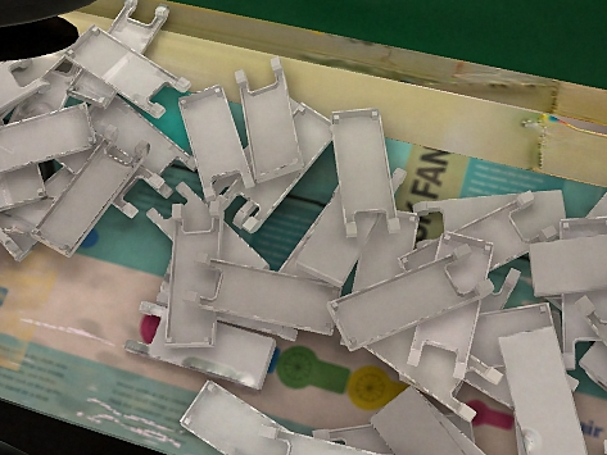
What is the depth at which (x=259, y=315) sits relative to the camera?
715 mm

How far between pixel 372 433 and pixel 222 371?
0.113 metres

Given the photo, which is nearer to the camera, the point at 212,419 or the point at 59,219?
the point at 212,419

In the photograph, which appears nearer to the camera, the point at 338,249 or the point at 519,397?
the point at 519,397

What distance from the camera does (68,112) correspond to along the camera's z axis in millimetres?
801

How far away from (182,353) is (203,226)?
97 mm

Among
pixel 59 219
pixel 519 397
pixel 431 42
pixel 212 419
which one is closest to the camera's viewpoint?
pixel 519 397

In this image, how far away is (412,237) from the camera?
752 millimetres

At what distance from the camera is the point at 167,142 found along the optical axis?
2.640 feet

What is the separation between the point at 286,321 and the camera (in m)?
0.714

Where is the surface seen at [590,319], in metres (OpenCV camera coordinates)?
(0.188, 0.060, 0.675)

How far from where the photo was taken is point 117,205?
772 millimetres

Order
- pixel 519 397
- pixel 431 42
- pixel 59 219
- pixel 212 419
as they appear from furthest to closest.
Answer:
pixel 431 42, pixel 59 219, pixel 212 419, pixel 519 397

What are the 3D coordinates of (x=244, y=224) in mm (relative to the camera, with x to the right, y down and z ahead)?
(-43, -2, 748)

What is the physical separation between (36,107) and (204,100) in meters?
0.141

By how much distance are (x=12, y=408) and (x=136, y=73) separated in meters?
0.598

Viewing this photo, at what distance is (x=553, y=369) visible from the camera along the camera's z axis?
0.669 m

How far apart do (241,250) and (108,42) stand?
223mm

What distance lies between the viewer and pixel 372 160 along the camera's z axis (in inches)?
29.65

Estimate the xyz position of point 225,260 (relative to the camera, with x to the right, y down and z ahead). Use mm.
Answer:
(-57, 24, 742)

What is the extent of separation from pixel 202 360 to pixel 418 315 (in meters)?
0.158

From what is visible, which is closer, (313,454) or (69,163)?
(313,454)

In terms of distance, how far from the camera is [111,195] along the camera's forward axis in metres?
0.768
